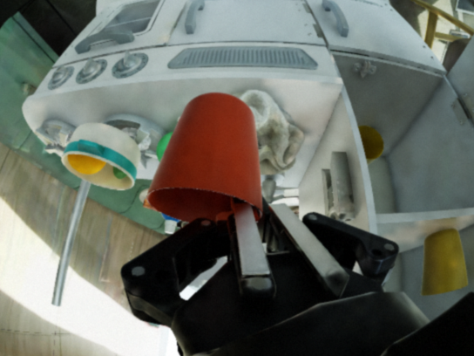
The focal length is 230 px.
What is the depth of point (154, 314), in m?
0.073
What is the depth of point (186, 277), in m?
0.102
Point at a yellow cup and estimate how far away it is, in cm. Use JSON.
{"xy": [437, 249], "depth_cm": 17.6}
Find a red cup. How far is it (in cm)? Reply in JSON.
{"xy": [227, 167], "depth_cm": 12.4}
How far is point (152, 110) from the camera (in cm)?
31.9
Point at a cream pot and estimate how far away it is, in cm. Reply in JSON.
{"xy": [101, 139], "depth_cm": 29.4}
